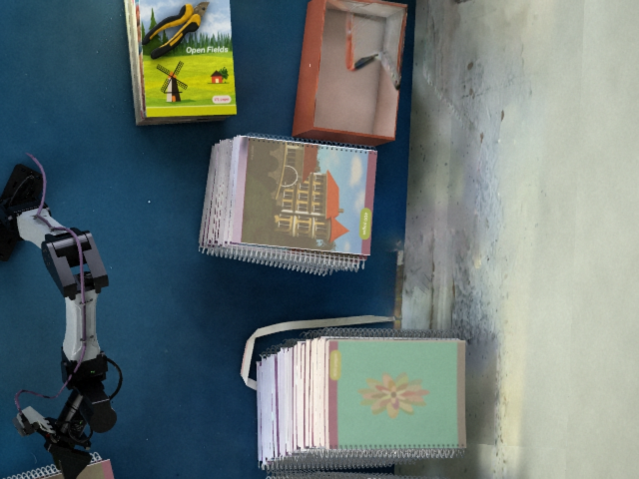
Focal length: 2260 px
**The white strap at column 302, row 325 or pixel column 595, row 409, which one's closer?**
pixel column 595, row 409

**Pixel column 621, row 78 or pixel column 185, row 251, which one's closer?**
pixel column 621, row 78

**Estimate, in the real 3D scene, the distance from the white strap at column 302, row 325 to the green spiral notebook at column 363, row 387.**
about 0.44 metres

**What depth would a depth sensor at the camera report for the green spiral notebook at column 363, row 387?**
about 4.46 metres

